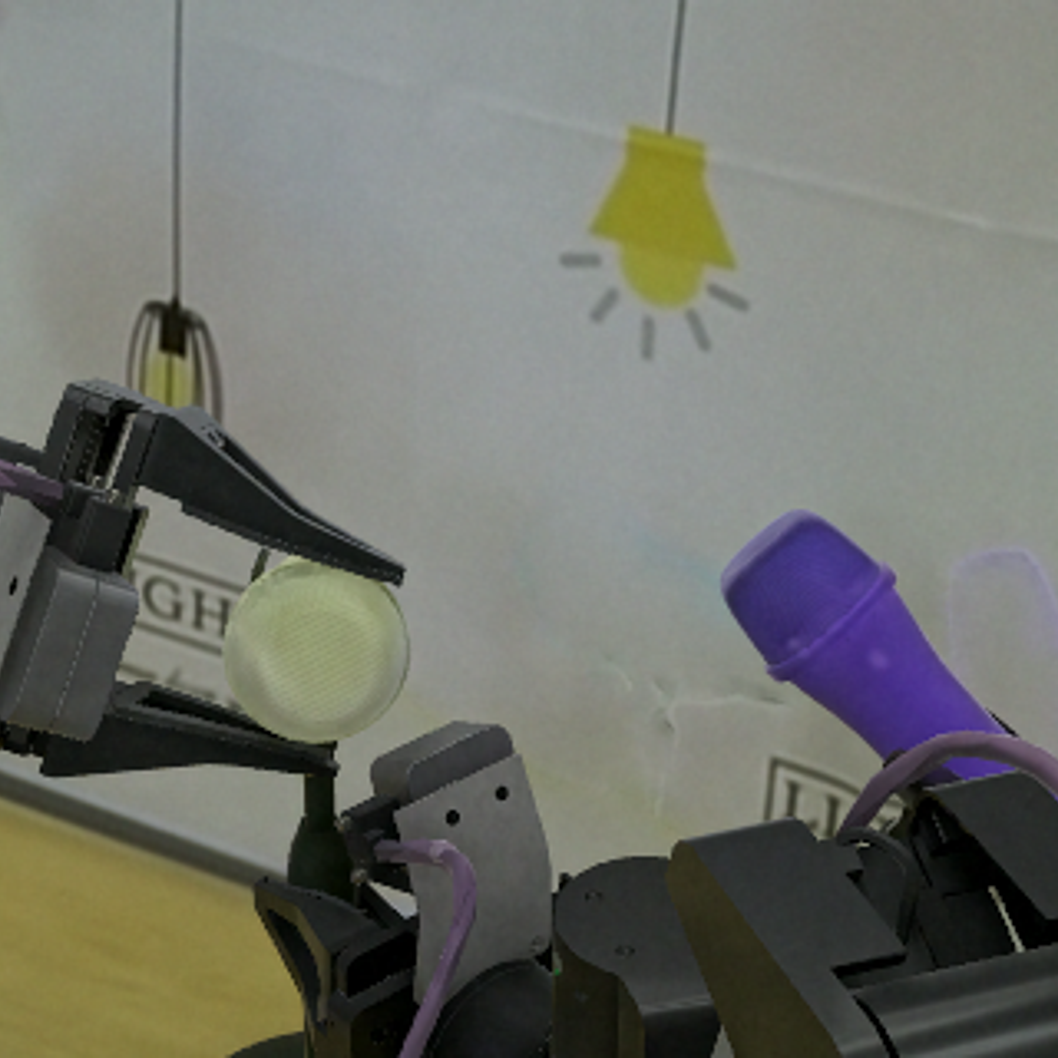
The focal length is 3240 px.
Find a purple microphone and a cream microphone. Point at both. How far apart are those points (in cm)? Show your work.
Purple microphone: pixel (838, 639), depth ≈ 97.3 cm
Cream microphone: pixel (309, 676), depth ≈ 86.6 cm
Offset in the image plane ≈ 15.1 cm
Depth offset = 97.3 - 86.6 = 10.7 cm
Total distance = sqrt(offset in the image plane^2 + depth offset^2) = sqrt(15.1^2 + 10.7^2) = 18.5 cm
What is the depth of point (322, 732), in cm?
87.2
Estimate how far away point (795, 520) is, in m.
0.983
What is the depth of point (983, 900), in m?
0.797
